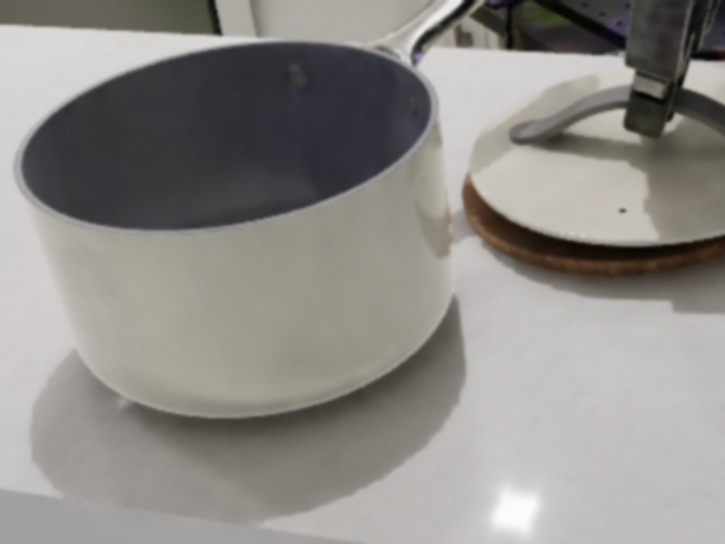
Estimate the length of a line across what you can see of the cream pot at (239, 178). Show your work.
Physical size ≈ 18.4 cm
Edges: (47, 270), (448, 187)
Size in pixels = √((448 - 47)² + (270 - 187)²) = 409 px
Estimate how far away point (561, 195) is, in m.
0.805
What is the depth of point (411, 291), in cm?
70.8
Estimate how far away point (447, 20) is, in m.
0.807
